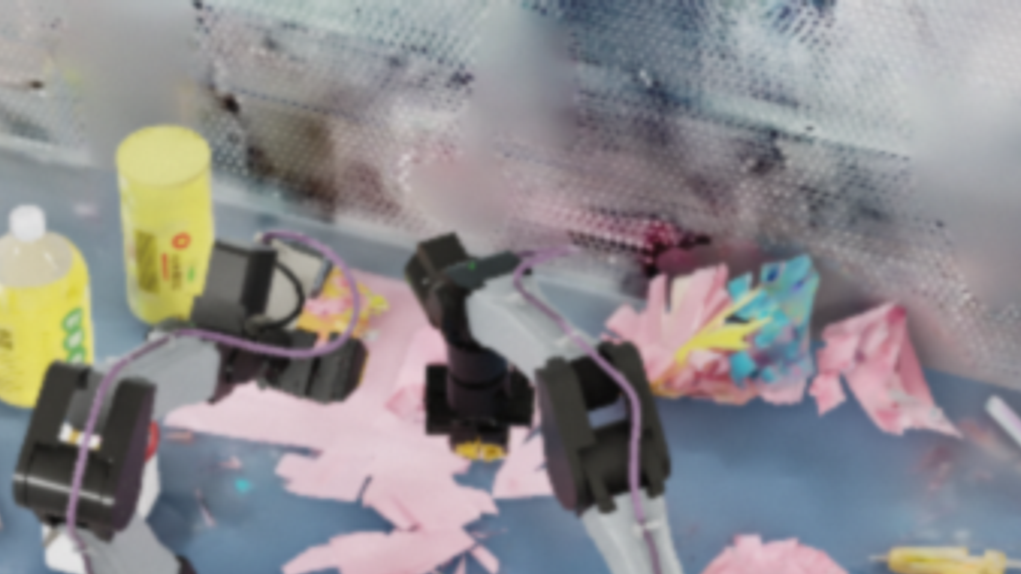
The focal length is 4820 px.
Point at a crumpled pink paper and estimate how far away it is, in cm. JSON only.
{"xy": [877, 342], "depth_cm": 452.2}
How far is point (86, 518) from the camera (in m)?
3.977
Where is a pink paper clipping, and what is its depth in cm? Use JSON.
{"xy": [409, 554], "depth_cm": 443.3}
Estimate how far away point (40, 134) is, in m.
4.871
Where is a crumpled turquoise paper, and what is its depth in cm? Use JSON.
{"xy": [765, 370], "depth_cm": 450.2}
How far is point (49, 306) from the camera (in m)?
4.515
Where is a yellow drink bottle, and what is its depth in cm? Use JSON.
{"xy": [19, 276], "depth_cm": 451.0}
